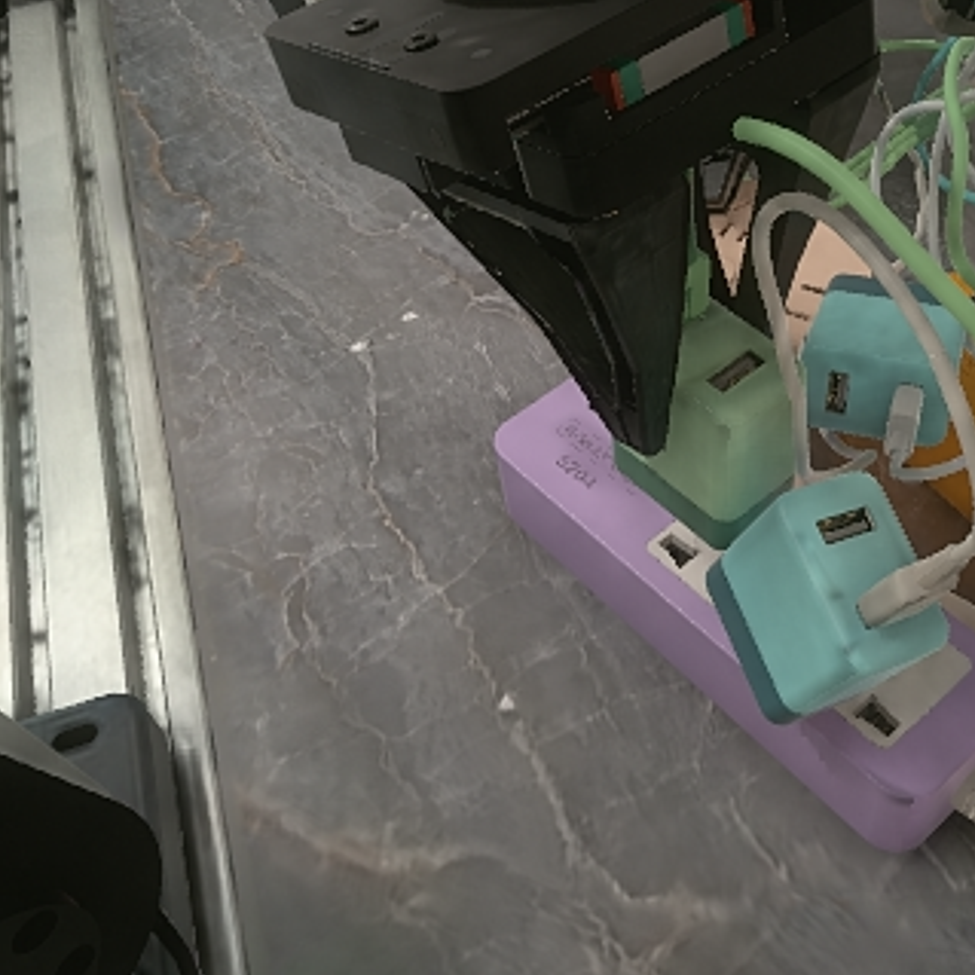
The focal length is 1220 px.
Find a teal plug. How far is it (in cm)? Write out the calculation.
Pixel: (780, 594)
Edges: (791, 490), (886, 679)
Apparent size = √((886 - 791)² + (679 - 490)²) = 212 px
Real size ≈ 4.3 cm
Depth = focal length · real size / apparent size = 1220 · 4.3 / 212 = 24.7 cm
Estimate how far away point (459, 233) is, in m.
0.25
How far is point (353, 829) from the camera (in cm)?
30.9
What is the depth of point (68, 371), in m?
0.41
